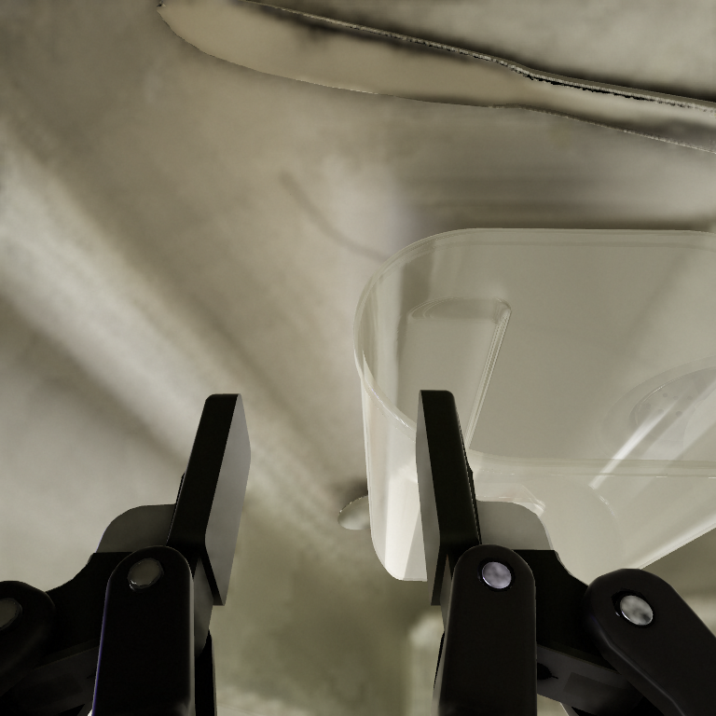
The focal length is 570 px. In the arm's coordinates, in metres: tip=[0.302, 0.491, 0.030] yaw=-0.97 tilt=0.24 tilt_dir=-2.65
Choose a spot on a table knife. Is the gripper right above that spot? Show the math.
Table knife: at (309, 51)
Going straight down, the gripper lands at: (350, 152)
Gap right in the image ≈ -0.011 m
Gap up in the image ≈ 0.035 m
Image right, in the arm's axes = (cos(yaw), sin(yaw)) = (cos(-0.97), sin(-0.97)) = (0.565, -0.825)
Image up, in the arm's axes = (-sin(yaw), cos(yaw)) = (0.825, 0.565)
Move = gap right * image right + gap up * image up = -0.011 * (0.565, -0.825) + 0.035 * (0.825, 0.565) = (0.023, 0.029) m
Target = tip + move = (0.302, 0.491) + (0.023, 0.029) = (0.325, 0.520) m
Distance to move = sqrt(0.023^2 + 0.029^2) = 0.037 m
Lined up (within 0.02 m)? 0.037 >= 0.02, so no
